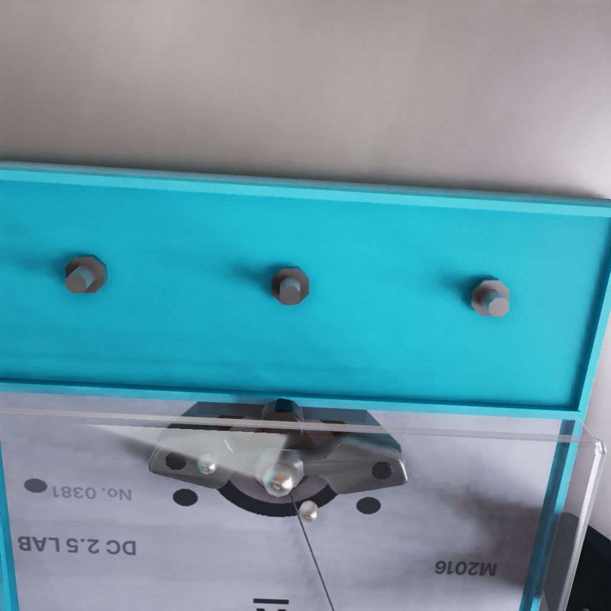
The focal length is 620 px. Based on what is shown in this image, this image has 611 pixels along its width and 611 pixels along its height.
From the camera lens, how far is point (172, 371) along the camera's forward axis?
9.5 cm

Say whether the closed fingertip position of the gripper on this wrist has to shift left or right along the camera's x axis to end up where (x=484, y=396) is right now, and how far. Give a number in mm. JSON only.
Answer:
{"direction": "right", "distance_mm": 33}

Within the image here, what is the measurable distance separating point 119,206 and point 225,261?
0.054ft

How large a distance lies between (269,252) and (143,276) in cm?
1.9

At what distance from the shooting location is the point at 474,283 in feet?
0.297

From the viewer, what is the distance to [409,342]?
0.094 m

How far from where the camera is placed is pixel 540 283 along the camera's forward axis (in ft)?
0.298

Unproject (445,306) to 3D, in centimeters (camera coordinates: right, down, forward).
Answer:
(2.1, 0.0, 9.2)

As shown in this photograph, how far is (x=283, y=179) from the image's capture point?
0.288 feet

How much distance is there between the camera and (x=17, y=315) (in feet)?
0.299

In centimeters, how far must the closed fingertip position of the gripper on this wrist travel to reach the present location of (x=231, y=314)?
4.2

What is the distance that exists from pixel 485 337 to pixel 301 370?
0.028 metres

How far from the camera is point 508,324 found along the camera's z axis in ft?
0.305

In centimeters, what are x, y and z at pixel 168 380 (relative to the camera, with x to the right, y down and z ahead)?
(-2.1, 1.1, 9.5)

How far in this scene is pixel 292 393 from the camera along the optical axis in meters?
0.096

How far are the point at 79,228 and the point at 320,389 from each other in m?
0.042

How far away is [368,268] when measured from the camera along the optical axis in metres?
0.090

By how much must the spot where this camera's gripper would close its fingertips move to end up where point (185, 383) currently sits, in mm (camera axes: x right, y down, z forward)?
(-13, -28, -13)

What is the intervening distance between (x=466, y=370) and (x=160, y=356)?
4.7 centimetres

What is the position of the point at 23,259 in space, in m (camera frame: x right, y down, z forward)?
(-0.040, -0.006, 0.088)
